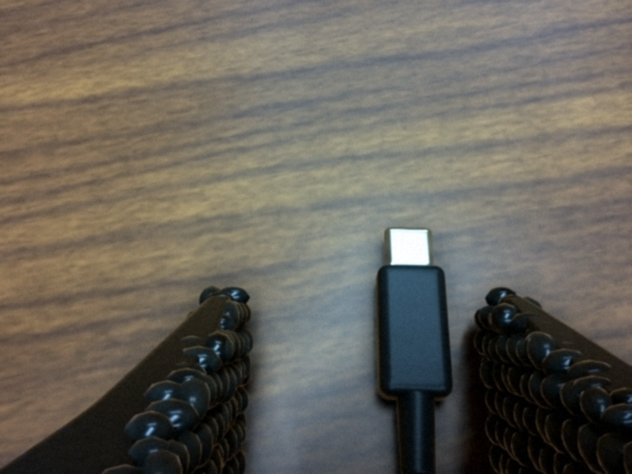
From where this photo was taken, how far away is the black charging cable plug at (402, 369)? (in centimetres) 9.2
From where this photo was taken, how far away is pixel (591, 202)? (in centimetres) 11.1
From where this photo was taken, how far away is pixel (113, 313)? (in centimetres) 10.3
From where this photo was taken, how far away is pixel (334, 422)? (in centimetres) 9.6
